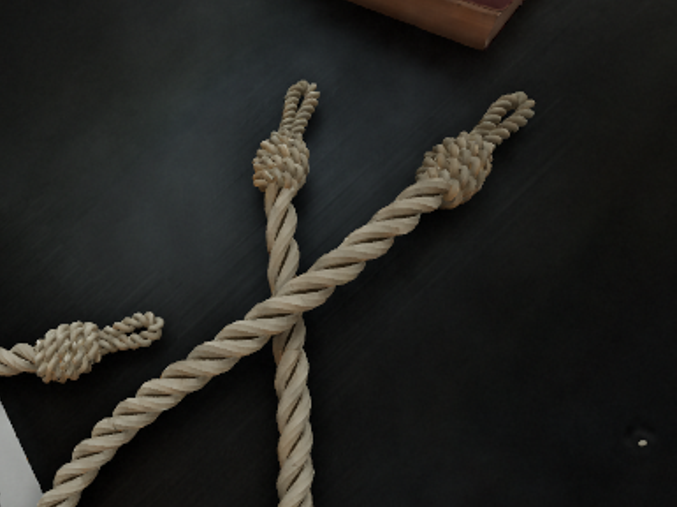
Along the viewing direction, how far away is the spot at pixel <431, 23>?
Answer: 216 mm
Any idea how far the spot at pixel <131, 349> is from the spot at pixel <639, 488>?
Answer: 165 mm
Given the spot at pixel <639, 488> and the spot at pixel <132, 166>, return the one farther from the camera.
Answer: The spot at pixel <132, 166>
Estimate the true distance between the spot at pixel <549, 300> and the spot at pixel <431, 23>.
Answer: 120 mm
